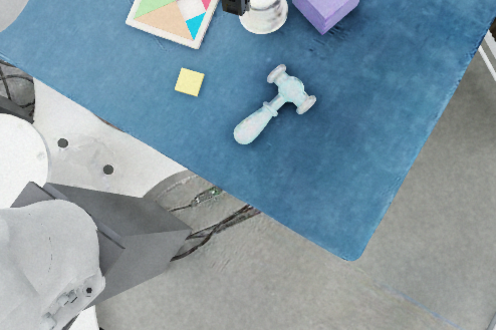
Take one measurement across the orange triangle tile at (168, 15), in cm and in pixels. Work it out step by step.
Actual size ≈ 4.9 cm
Opposite edges: (163, 30), (174, 1)
Apparent size = √((174 − 163)² + (30 − 1)²) = 31 px
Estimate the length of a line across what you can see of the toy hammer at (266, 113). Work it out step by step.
Actual size ≈ 12.6 cm
Opposite edges: (238, 142), (300, 80)
Apparent size = √((300 − 238)² + (142 − 80)²) = 88 px
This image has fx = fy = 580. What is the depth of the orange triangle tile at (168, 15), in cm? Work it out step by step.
Depth = focal length × actual size / apparent size = 580 × 4.9 / 31 = 91.7 cm
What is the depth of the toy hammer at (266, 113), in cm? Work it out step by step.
Depth = focal length × actual size / apparent size = 580 × 12.6 / 88 = 83.0 cm
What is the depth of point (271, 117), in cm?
85.7
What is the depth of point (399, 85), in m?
0.858
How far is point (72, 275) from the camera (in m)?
0.733
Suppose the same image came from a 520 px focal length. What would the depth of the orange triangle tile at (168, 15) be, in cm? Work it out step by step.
Depth = focal length × actual size / apparent size = 520 × 4.9 / 31 = 82.2 cm
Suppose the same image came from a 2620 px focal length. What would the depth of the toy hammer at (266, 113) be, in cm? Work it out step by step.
Depth = focal length × actual size / apparent size = 2620 × 12.6 / 88 = 375.1 cm
